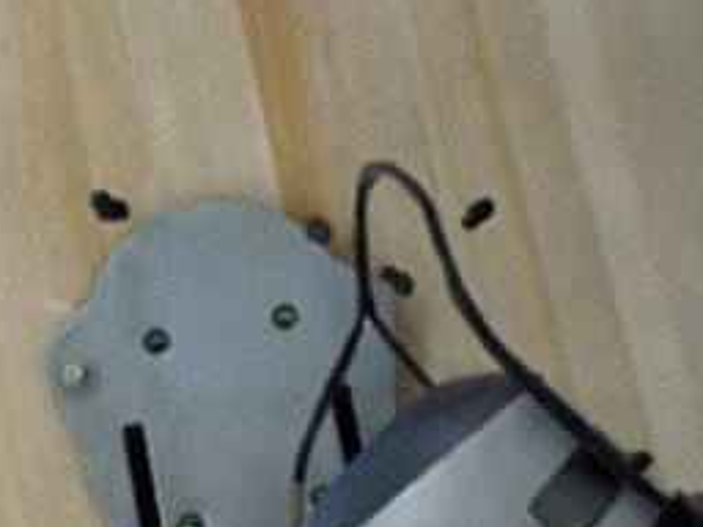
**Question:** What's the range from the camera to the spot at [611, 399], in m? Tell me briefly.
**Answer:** The spot at [611, 399] has a depth from the camera of 0.927 m.

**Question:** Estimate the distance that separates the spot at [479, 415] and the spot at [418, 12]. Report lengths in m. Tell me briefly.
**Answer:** Going straight from the spot at [479, 415] to the spot at [418, 12] covers 0.464 m.

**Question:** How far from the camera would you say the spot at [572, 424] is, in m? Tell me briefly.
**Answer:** The spot at [572, 424] sits 0.549 m from the camera.

